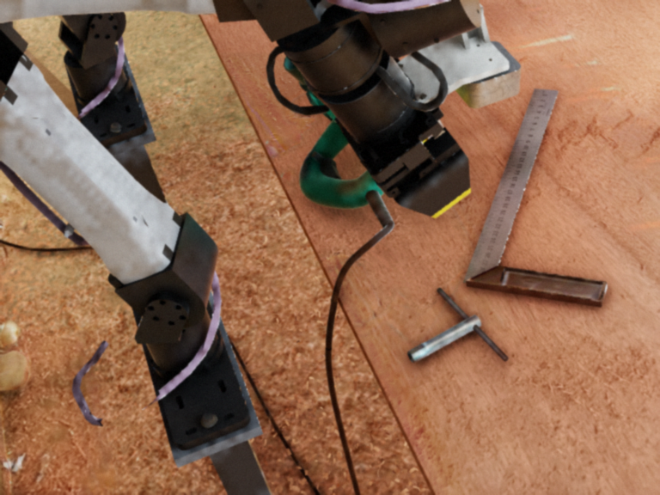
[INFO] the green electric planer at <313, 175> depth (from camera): 1.07 meters
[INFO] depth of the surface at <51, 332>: 2.01 meters
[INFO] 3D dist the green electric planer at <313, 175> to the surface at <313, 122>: 0.14 meters
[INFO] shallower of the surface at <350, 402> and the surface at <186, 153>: the surface at <350, 402>
